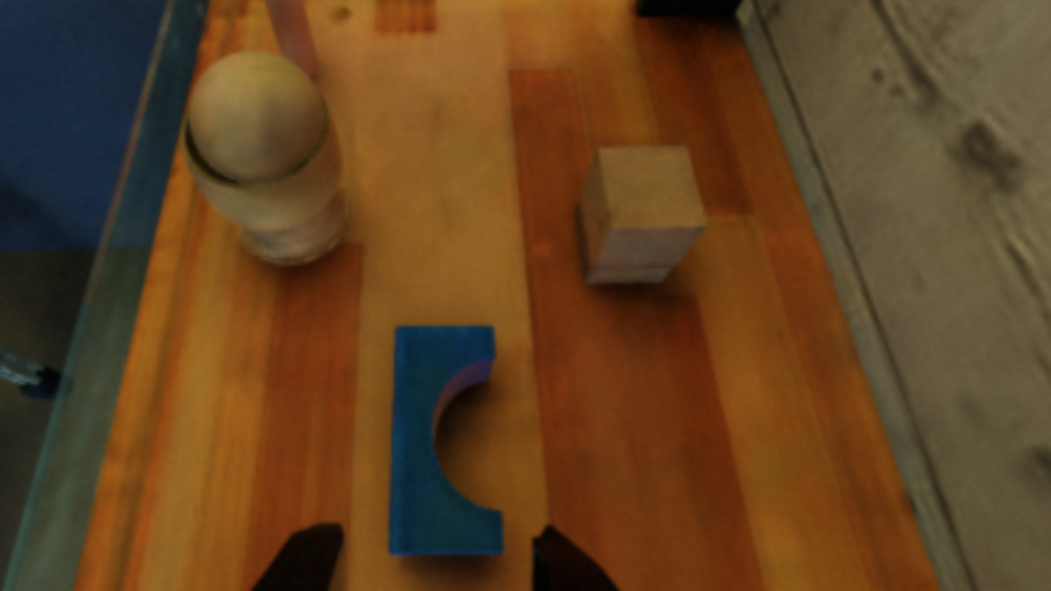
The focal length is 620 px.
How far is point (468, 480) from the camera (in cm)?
19.2
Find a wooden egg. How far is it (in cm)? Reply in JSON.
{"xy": [229, 108], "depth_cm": 16.8}
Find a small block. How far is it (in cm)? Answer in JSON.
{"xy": [619, 276], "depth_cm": 21.6}
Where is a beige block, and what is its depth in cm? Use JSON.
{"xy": [662, 210], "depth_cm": 18.8}
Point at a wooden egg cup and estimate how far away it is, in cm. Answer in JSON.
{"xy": [300, 198], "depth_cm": 18.9}
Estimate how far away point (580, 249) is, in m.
0.224
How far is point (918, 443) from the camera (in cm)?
18.4
